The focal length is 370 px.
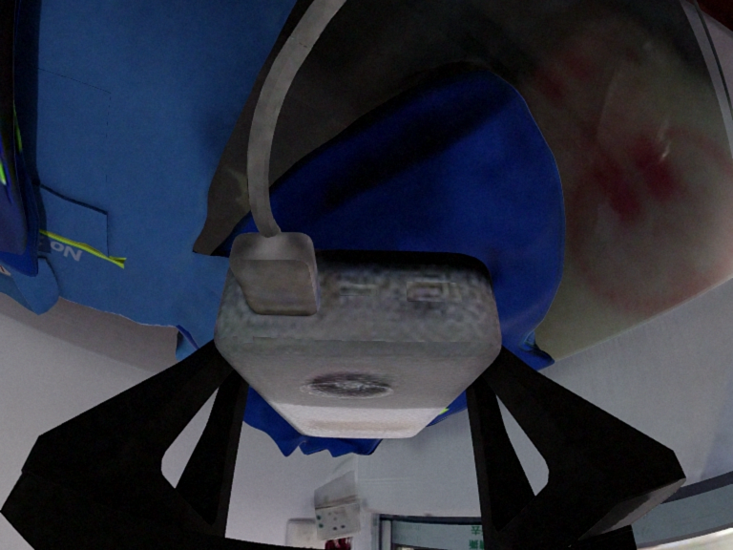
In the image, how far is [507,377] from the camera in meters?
0.082

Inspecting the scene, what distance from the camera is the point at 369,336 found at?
0.076 m

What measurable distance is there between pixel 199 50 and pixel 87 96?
0.281 feet

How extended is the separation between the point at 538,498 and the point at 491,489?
0.029m

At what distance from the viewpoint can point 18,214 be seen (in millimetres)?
188

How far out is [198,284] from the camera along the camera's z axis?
1.015ft

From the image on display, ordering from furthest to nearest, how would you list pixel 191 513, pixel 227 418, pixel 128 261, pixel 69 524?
1. pixel 128 261
2. pixel 227 418
3. pixel 191 513
4. pixel 69 524

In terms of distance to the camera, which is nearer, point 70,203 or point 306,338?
point 306,338

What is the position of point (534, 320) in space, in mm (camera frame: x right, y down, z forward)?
(161, 43, 325)

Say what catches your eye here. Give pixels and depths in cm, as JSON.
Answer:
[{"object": "white cable", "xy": [279, 258], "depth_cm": 6.0}, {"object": "white power bank", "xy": [373, 335], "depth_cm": 7.6}]

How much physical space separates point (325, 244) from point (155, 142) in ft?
0.432

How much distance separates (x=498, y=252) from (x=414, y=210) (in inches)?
2.59

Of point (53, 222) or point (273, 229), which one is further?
point (53, 222)

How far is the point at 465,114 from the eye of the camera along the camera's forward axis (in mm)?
154

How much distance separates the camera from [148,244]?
266 mm

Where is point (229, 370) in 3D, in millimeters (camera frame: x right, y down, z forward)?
(-38, 26, 95)

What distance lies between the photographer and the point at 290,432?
0.454 m

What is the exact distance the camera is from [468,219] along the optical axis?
0.189 meters
